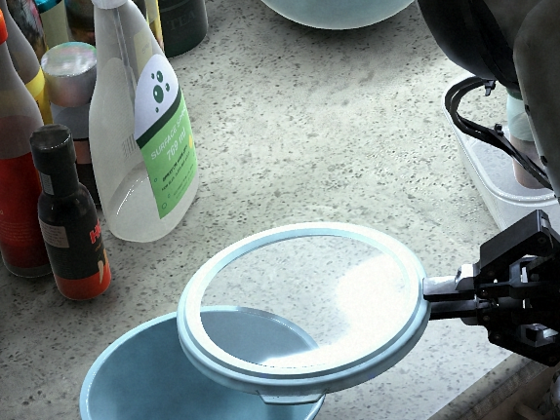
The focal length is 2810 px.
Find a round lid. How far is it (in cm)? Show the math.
Location: (256, 286)
Endpoints: (187, 358), (420, 262)
Span in pixels = sqrt((420 - 187)^2 + (358 - 262)^2) = 252 px
Physical span ≈ 18.8 cm
Distance from the camera = focal length * physical span / span in pixels = 2810 * 18.8 / 252 = 209.6 cm
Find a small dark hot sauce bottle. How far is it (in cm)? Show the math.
Location: (62, 232)
Endpoints: (44, 239), (100, 226)
Span in pixels = sqrt((100 - 44)^2 + (239 - 226)^2) = 57 px
Physical span ≈ 4.6 cm
Distance from the camera = focal length * physical span / span in pixels = 2810 * 4.6 / 57 = 226.8 cm
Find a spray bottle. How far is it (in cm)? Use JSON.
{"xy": [132, 67], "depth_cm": 225.3}
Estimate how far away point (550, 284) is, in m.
2.03
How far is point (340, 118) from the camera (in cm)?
244.4
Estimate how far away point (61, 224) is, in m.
2.23
